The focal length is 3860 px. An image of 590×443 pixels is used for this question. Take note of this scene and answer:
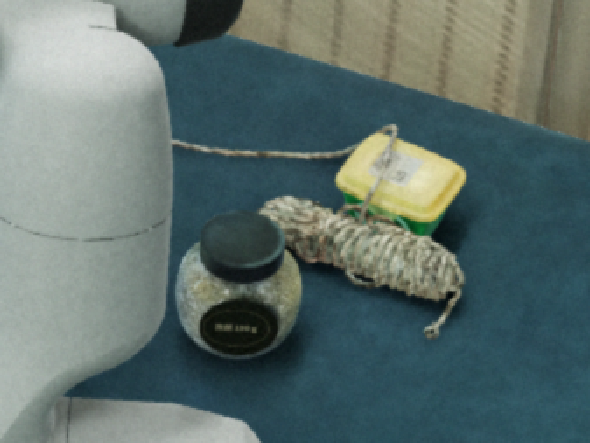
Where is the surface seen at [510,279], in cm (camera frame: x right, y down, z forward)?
(17.0, 4.6, 305.9)

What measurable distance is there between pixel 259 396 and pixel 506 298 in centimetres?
22.9

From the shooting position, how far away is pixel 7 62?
227.0 cm

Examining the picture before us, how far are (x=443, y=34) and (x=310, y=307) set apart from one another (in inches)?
20.53

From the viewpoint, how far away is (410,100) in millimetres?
3210

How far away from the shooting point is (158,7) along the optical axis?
229.5 cm

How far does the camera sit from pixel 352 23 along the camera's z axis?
3556 millimetres

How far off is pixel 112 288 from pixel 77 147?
9.2 cm

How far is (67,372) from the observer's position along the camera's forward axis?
7.518 feet

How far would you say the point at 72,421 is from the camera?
92.55 inches

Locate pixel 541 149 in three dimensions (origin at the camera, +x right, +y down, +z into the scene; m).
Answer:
(0.203, -0.059, 3.176)

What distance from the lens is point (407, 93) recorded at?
3.216 metres

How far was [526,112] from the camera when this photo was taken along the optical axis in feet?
11.261

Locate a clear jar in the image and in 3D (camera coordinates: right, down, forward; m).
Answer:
(240, 333), at (-0.041, 0.085, 2.941)
